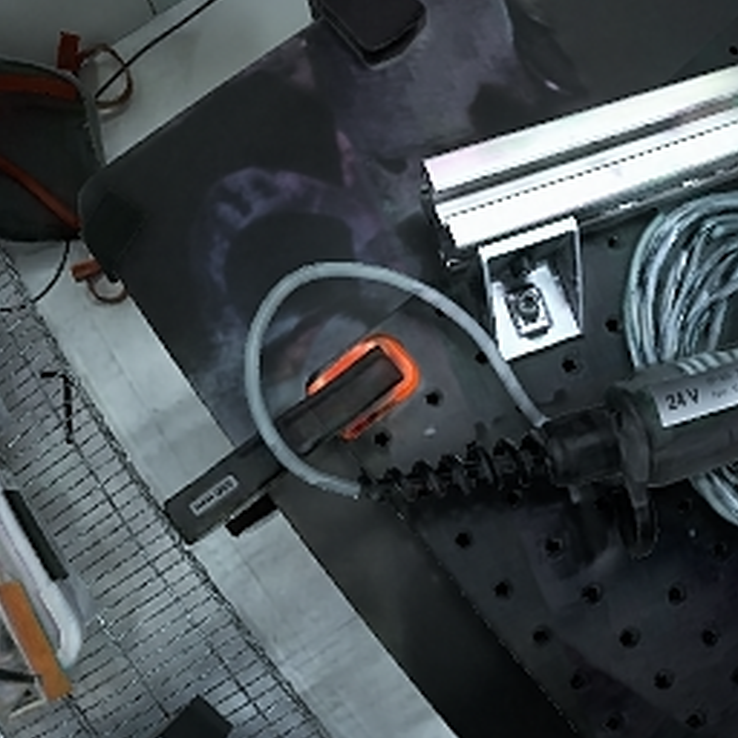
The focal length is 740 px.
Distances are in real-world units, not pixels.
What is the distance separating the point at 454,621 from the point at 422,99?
23.0cm

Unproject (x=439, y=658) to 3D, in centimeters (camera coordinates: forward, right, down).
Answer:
(28.7, 3.0, 11.8)

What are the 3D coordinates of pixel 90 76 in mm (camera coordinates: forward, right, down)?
(1158, -486, -505)

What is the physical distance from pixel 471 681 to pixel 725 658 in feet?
0.344

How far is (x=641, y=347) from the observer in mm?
294

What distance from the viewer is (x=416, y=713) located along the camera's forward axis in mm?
988

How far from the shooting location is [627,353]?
0.963ft

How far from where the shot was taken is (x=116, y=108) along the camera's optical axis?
1.146 metres

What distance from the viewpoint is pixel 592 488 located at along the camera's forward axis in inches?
11.21

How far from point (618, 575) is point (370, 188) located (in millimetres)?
195

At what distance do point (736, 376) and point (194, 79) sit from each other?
1.120 meters

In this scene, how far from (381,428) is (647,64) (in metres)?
0.220

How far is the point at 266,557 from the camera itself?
3.368 ft

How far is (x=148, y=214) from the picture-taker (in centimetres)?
31.9

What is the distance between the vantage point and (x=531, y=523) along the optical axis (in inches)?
11.14

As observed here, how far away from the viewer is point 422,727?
38.73 inches

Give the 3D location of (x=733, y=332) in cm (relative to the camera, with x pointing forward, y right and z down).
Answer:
(29.4, 15.7, -0.9)

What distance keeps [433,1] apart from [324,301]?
16.4 centimetres
